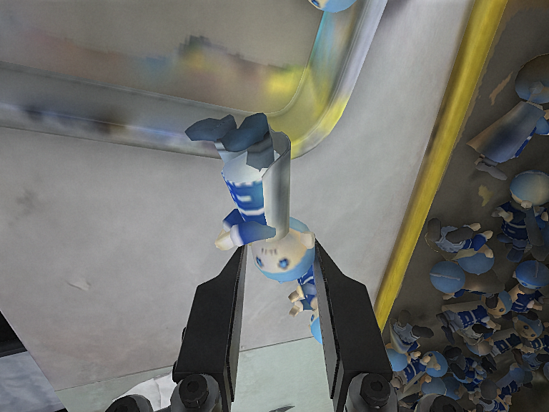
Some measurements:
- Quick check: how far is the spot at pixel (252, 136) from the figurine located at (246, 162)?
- Approximately 0.012 metres.
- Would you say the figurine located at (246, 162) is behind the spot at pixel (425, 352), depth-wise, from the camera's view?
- Nope.
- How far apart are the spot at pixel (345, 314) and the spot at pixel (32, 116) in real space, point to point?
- Approximately 0.130 metres.
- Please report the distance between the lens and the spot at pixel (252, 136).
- Approximately 0.084 metres.
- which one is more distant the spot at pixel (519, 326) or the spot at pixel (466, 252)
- The spot at pixel (519, 326).
